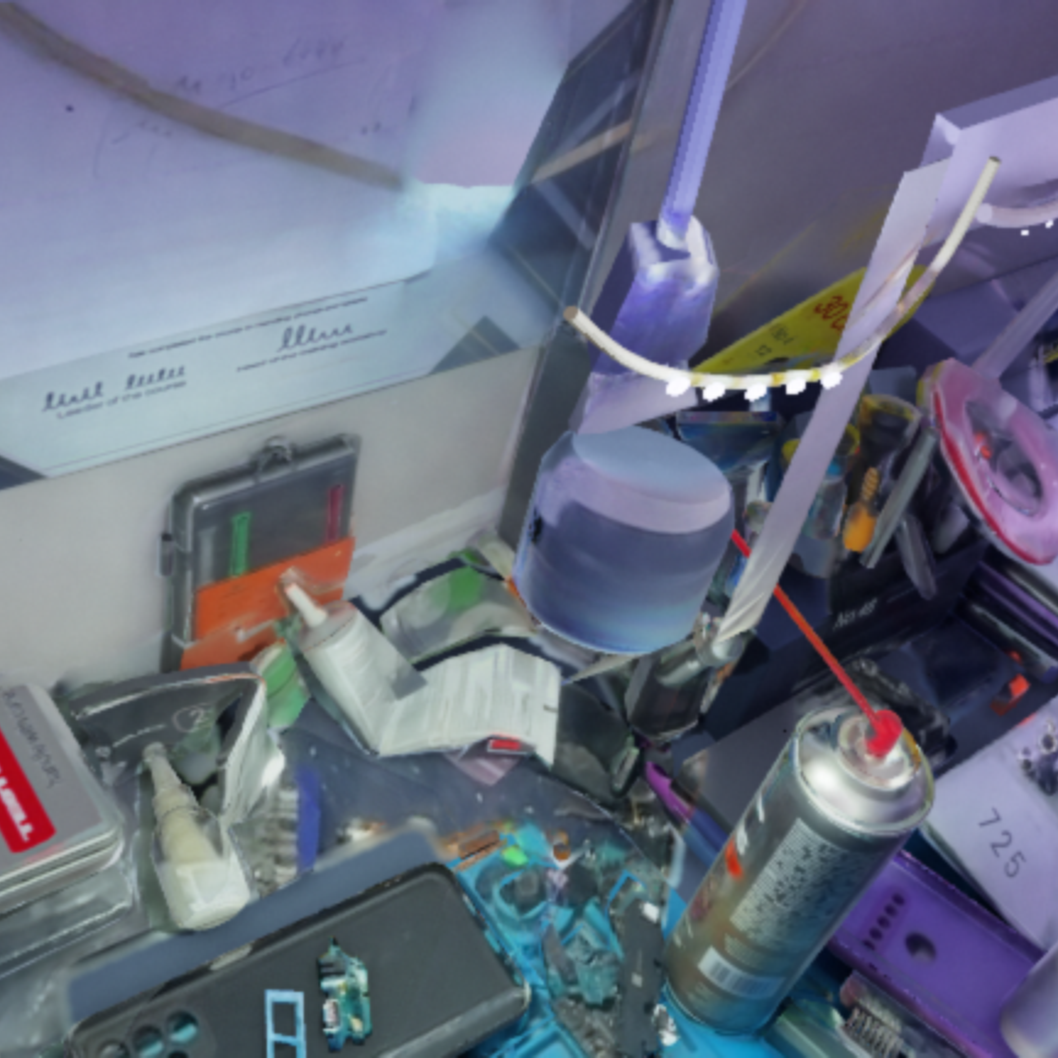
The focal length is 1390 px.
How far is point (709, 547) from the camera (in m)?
0.37
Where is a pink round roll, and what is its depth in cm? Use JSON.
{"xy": [985, 468], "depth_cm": 70.0}
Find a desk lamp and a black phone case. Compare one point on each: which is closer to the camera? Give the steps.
Desk lamp: pixel (598, 571), depth ≈ 36.3 cm
Black phone case: pixel (446, 961), depth ≈ 59.0 cm
Comparison: 36.3 < 59.0
Answer: desk lamp
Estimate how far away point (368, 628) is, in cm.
66.3
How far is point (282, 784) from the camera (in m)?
0.64
